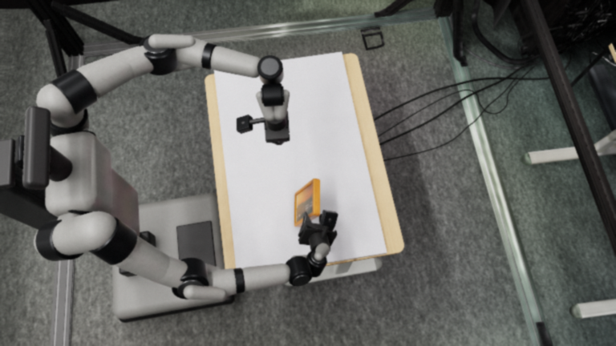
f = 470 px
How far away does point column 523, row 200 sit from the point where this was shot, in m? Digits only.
2.25
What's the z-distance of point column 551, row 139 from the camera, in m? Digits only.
2.36
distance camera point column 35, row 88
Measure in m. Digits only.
2.46
